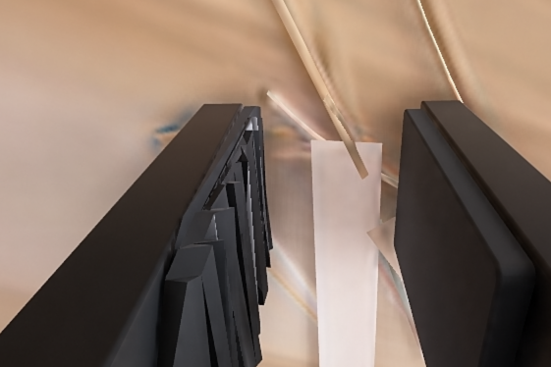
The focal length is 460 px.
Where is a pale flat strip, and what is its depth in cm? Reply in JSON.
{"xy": [337, 190], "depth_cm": 8.6}
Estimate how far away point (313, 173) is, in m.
0.084
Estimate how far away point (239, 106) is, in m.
0.074
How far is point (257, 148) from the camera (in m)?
0.067
